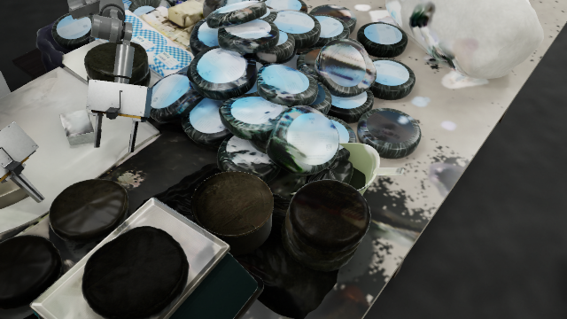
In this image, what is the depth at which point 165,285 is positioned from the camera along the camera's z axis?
0.894 m

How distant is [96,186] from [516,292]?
5.619 ft

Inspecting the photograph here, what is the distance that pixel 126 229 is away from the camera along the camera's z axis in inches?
40.66

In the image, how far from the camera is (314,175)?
52.77 inches

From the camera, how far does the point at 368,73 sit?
1.559 metres

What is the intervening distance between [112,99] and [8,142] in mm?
281

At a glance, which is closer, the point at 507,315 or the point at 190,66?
the point at 190,66

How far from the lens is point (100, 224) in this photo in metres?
1.179

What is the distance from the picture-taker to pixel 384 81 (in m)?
1.621

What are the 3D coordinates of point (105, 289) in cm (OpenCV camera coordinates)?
(-33.4, 24.4, 88.0)

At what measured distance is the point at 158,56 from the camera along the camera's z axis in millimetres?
1662

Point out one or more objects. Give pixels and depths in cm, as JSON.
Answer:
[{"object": "wrapped tea cake", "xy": [282, 92], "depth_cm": 136.9}, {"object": "pale green container", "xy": [359, 155], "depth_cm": 137.6}, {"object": "dark tea cake", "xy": [70, 221], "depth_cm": 117.4}]

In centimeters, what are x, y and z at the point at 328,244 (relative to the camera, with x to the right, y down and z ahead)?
(10.1, 19.1, 105.7)

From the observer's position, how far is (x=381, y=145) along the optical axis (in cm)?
141.3

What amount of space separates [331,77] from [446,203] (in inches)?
43.41

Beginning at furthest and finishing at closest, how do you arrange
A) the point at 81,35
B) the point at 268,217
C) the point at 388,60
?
the point at 81,35
the point at 388,60
the point at 268,217

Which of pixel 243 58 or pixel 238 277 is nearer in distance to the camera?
pixel 238 277

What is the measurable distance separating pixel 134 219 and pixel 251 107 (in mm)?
474
